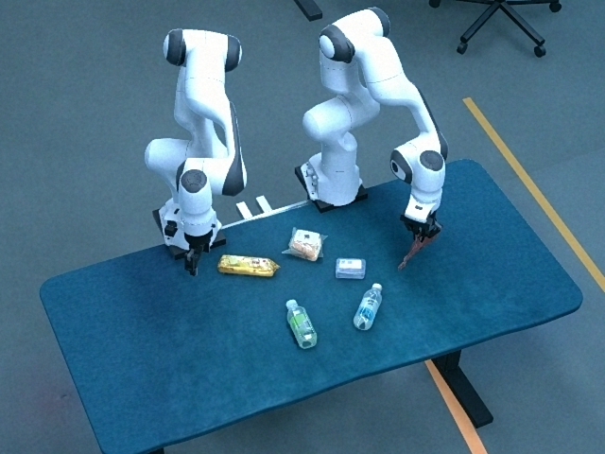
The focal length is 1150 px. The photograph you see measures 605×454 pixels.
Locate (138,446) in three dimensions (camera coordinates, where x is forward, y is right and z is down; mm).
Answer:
(3121, -446, 598)

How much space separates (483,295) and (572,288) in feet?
0.916

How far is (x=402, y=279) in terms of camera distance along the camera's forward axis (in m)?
3.537

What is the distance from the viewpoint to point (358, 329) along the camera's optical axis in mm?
3405

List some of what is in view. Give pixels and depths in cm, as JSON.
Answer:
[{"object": "reddish cloth", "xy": [414, 250], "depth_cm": 345.8}, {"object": "yellow snack package", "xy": [247, 263], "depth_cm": 352.5}, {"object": "packaged bread", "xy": [303, 249], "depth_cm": 355.7}, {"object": "clear plastic box", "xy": [350, 270], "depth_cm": 351.9}]

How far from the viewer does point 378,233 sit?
144.22 inches

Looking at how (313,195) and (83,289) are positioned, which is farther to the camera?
(313,195)

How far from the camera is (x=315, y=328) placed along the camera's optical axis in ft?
11.166

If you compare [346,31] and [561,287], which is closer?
[346,31]

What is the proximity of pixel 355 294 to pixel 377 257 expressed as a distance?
0.544 ft

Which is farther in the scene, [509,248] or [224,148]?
[509,248]

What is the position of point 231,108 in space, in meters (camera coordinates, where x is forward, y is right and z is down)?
(3.104, -0.193, -0.321)

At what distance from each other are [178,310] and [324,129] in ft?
2.292

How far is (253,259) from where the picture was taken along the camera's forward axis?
353.6 cm

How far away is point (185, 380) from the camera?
326.9cm

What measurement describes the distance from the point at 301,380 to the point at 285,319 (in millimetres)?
224

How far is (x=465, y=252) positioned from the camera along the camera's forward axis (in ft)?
11.872

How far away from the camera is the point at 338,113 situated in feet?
11.325
